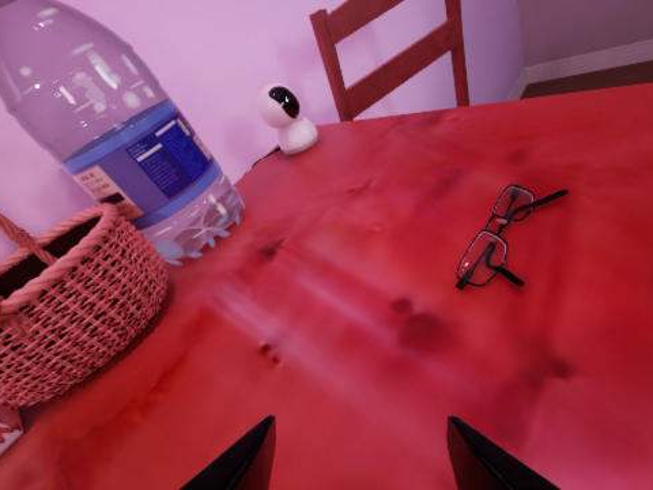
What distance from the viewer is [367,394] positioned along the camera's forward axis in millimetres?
239

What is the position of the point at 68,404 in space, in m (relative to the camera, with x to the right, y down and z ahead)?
(-0.277, 0.172, 0.392)

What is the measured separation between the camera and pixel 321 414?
244 mm

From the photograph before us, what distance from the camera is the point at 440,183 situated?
0.384 m

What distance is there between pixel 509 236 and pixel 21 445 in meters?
0.521

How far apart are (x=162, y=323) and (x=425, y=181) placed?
0.353m

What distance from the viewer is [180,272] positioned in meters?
0.509

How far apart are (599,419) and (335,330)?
182mm

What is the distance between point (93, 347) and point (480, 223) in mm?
414

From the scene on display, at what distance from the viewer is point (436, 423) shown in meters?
0.205

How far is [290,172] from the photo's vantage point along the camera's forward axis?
1.995ft

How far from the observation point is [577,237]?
0.253 metres

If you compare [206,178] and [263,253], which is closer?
[263,253]

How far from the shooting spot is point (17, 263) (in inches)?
18.83

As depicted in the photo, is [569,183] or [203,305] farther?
[203,305]

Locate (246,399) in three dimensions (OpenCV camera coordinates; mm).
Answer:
(-63, 124, 285)

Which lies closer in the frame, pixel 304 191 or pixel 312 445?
pixel 312 445
